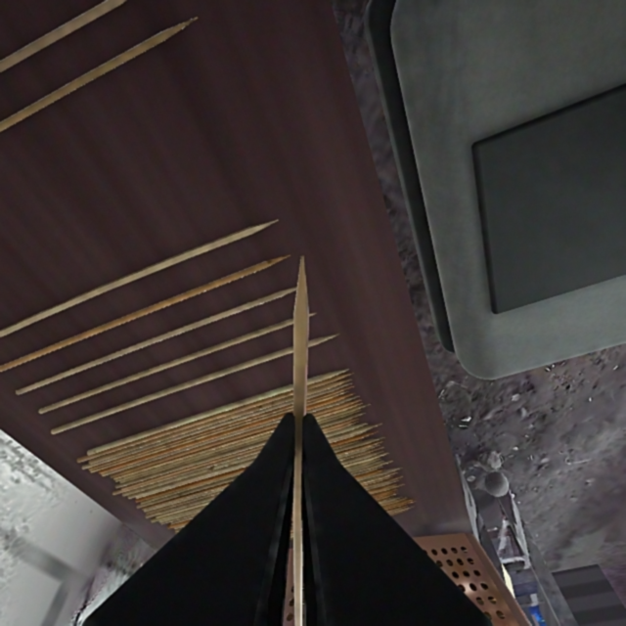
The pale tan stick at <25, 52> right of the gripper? Nope
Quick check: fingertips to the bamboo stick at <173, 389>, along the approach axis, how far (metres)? 0.12 meters
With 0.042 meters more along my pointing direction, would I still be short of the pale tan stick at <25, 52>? Yep
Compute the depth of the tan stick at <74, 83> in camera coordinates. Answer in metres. 0.15 meters
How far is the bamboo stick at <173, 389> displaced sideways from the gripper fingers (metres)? Left: 0.09 meters
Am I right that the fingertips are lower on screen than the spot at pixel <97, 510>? Nope
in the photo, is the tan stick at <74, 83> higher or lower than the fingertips Higher
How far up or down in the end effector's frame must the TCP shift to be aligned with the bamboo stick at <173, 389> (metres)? Down: 0.07 meters
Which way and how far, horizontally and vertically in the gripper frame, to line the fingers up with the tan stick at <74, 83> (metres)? Left: 0.10 meters and up: 0.11 meters
